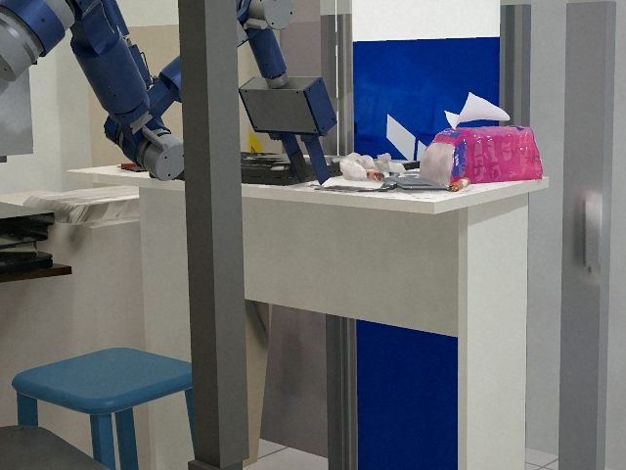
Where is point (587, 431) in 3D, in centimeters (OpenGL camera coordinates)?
(50.8, -36.3, -204.6)

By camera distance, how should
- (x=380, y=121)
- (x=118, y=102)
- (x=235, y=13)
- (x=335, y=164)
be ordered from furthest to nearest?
(x=380, y=121) → (x=335, y=164) → (x=118, y=102) → (x=235, y=13)

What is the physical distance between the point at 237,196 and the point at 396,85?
137.4 centimetres

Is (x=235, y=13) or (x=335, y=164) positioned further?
(x=335, y=164)

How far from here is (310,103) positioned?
5.636 ft

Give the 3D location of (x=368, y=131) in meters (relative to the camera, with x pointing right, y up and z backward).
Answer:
(0.112, 0.209, -2.231)

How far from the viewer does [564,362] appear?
2058mm

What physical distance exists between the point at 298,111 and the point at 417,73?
0.463 meters

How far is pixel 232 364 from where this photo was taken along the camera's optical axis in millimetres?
853

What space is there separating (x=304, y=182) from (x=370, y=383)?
58.9 cm

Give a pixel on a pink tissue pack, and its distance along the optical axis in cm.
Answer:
[443, 166], 183.5 cm

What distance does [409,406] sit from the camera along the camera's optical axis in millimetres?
2255

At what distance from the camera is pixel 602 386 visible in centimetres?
203.2

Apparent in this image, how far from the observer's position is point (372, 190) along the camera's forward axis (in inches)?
68.73

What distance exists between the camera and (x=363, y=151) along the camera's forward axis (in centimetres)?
224.6

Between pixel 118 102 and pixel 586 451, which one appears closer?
pixel 118 102

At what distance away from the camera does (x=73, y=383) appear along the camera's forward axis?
6.541 feet

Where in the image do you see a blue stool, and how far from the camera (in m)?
(156, 376), 2.026 m

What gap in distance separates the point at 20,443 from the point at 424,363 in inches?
31.57
